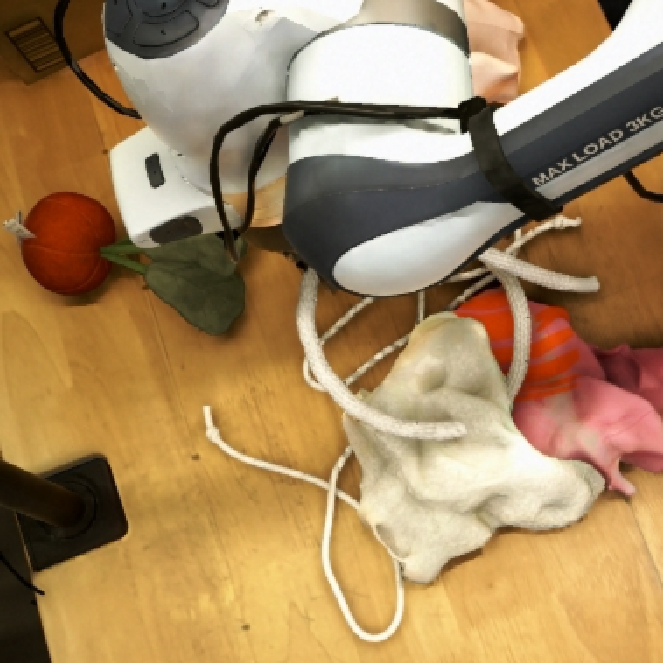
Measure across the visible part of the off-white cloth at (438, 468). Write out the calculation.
Actual span: about 13.5 cm
Opposite edges: (365, 526), (510, 412)
Span in the image = sqrt((510 - 365)^2 + (526 - 412)^2) = 184 px
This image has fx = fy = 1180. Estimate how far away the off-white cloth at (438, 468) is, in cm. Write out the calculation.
Distance = focal length * actual span / span in the image = 1180 * 13.5 / 184 = 86.6 cm
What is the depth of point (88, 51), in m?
1.053
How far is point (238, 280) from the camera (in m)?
0.972
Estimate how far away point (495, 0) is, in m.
1.039
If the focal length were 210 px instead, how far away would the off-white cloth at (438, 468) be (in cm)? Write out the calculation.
Distance = focal length * actual span / span in the image = 210 * 13.5 / 184 = 15.4 cm
